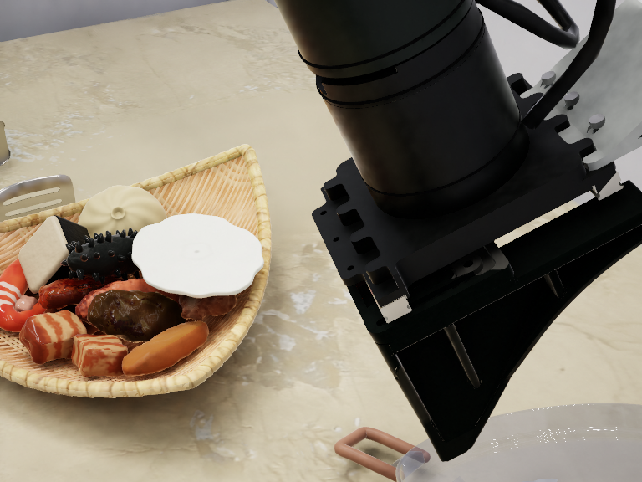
how far the orange-brown oval food seen at (169, 340) from the surface at (577, 99)
Round it.
Approx. 30 cm
how far the surface at (114, 79) from the surface at (401, 33)
Round it.
Approx. 72 cm
how far the surface at (33, 14) from the surface at (61, 47)
Round it.
Approx. 5 cm
how far the surface at (486, 402) from the surface at (40, 468)
Round it.
Approx. 27 cm
